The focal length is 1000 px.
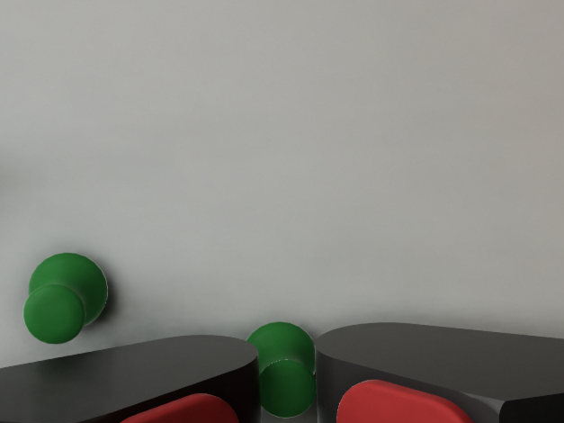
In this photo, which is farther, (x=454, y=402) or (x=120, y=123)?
(x=120, y=123)

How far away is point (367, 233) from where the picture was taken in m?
0.203

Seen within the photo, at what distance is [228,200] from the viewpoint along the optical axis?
0.200 metres

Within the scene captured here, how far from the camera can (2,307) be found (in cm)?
20.0

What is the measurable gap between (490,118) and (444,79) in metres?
0.012

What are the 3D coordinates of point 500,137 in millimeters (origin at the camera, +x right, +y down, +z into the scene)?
(44, -15, 202)

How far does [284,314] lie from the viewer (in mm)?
204

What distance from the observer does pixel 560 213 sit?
20.5 centimetres

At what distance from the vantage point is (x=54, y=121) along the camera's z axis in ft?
0.639

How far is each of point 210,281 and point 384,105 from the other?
0.049 m

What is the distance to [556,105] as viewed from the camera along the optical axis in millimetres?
201

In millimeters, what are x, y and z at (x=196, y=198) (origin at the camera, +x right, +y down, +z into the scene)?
(-17, -3, 199)

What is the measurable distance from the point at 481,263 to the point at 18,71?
10.0 cm

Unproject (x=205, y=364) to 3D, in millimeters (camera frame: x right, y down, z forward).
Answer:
(-13, 27, 174)

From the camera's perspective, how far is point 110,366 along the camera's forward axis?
0.574 feet

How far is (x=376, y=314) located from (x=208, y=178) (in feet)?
0.145

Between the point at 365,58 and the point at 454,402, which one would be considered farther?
the point at 365,58

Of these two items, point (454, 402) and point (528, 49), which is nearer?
point (454, 402)

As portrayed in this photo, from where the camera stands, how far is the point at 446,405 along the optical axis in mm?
156

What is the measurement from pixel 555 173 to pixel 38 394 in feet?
0.361

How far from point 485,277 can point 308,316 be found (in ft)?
0.121
